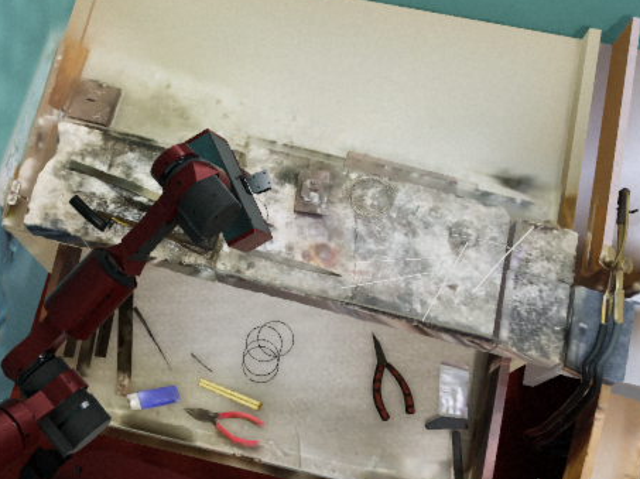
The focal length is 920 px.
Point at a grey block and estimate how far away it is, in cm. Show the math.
Pixel: (550, 280)
Opposite edges: (524, 361), (547, 226)
Size in pixels = √((547 − 524)² + (361 − 226)²) = 137 px
True size ≈ 20.3 cm
Depth = focal length × true size / size in pixels = 920 × 20.3 / 137 = 136.3 cm
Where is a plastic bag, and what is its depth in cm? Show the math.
Pixel: (449, 403)
Opposite edges: (452, 416), (454, 361)
Size in pixels = √((454 − 452)² + (416 − 361)²) = 55 px
True size ≈ 8.7 cm
Depth = focal length × true size / size in pixels = 920 × 8.7 / 55 = 145.5 cm
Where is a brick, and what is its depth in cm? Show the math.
Pixel: (369, 167)
Opposite edges: (346, 158), (457, 186)
Size in pixels = √((457 − 346)² + (186 − 158)²) = 114 px
True size ≈ 17.1 cm
Depth = focal length × true size / size in pixels = 920 × 17.1 / 114 = 138.0 cm
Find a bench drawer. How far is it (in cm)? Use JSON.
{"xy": [327, 421], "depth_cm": 149.6}
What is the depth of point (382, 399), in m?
1.487
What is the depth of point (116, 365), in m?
1.549
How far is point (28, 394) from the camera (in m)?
1.132
